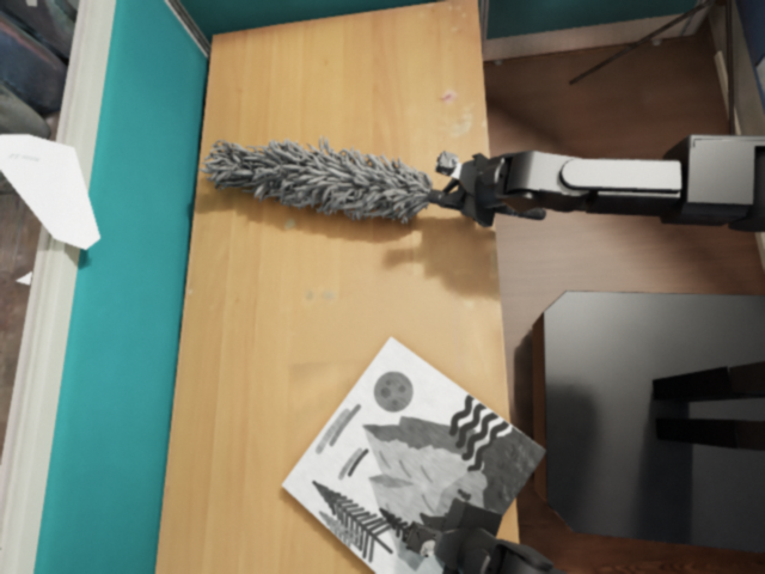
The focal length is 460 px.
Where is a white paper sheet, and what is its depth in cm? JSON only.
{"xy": [26, 162], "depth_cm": 59.0}
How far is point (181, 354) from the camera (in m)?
0.87
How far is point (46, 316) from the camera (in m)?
0.63
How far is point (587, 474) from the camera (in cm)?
114.9
